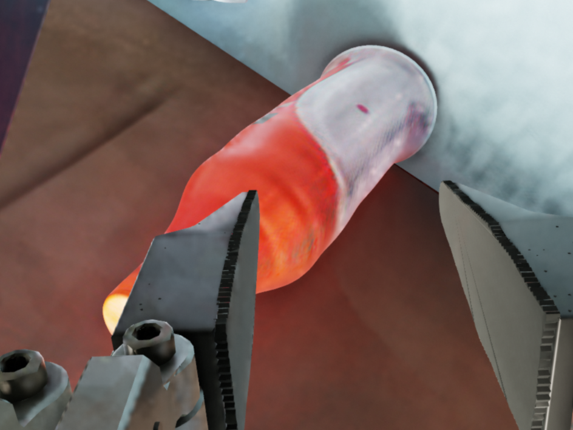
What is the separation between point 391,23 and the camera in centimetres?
48.2

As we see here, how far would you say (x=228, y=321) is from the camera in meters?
0.079

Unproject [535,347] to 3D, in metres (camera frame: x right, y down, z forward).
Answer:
(0.030, 0.016, 0.079)

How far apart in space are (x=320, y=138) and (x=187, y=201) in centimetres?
8.7

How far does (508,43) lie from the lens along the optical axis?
44.8cm

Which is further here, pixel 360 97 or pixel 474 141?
pixel 474 141

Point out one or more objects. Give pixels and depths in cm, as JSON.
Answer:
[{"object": "red bottle", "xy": [356, 113], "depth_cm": 41.5}]

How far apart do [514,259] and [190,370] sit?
0.044 m

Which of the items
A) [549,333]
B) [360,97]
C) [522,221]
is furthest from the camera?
[360,97]

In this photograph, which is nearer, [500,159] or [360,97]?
[360,97]

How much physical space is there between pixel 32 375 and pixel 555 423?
0.061 m

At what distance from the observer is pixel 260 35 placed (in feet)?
1.775

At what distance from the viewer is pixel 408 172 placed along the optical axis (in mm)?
537

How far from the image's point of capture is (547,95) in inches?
17.80

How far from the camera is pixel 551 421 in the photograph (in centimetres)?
8.1

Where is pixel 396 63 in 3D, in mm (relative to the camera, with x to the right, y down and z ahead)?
(79, -109, 471)

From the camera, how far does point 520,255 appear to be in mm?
87

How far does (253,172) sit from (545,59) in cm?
22.9
